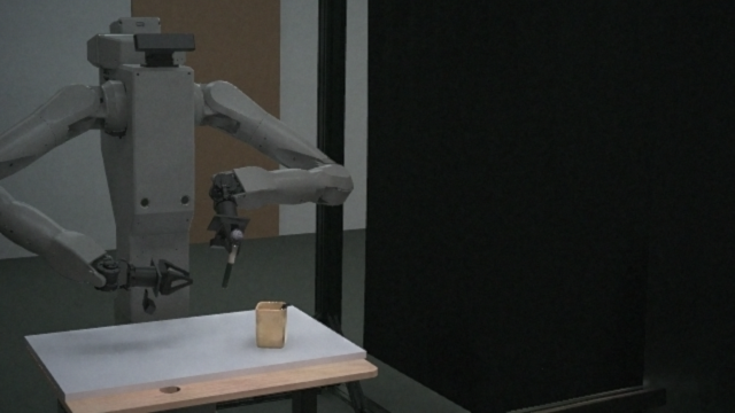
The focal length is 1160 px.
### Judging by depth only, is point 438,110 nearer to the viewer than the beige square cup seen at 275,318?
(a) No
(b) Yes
a

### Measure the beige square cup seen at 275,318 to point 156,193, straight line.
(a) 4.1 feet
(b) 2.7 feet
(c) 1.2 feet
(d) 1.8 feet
d

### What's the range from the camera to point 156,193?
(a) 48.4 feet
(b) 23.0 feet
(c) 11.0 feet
c

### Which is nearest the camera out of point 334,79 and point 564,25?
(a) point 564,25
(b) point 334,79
a

